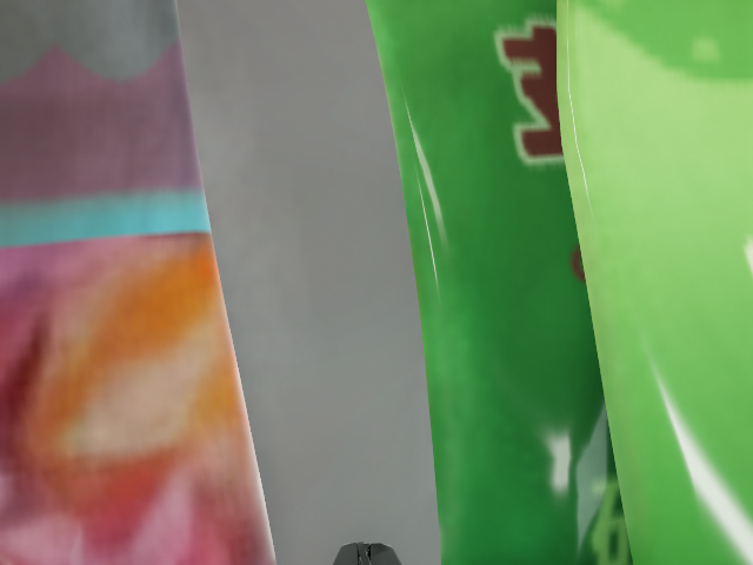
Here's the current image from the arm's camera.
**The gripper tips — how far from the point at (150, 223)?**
0.057 m.

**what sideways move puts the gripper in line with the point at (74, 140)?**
0.035 m to the left.

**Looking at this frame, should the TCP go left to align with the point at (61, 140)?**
Yes.

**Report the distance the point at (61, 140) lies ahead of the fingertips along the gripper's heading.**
0.014 m.

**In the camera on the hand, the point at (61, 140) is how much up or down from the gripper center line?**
0.059 m up.

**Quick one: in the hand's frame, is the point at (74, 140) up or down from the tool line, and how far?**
0.059 m up.

